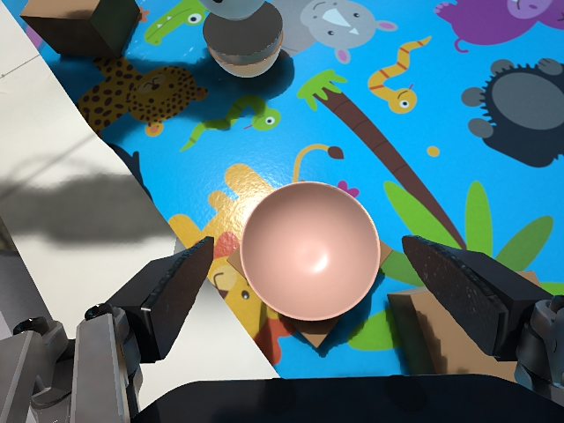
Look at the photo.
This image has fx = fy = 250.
Q1. Looking at this photo, what's the depth of the spot at (290,38), in inches? No need to be exact. Tell me briefly.
A1. Looks like 12 inches.

Q2. Give me the depth of the spot at (330,182). [inches] No need to be exact. Tell me briefly.
A2. About 9 inches.

Q3. How far is the spot at (422,185) from me, looking through this camera, in inches? No need to be exact. Tell me briefly.
A3. The depth is 9 inches.

Q4. Which is closer: the spot at (451,71), the spot at (223,223)? Tell me briefly.
A4. That's the spot at (223,223).

Q5. Which of the spot at (536,111) and the spot at (3,337) is at the greater distance from the camera? Tell me briefly.
A5. The spot at (3,337) is deeper.

Q6. Could you tell me how far apart the spot at (3,337) and the spot at (330,182) really are, in inches? No need to be exact. Tell me briefly.
A6. Around 22 inches, point to point.

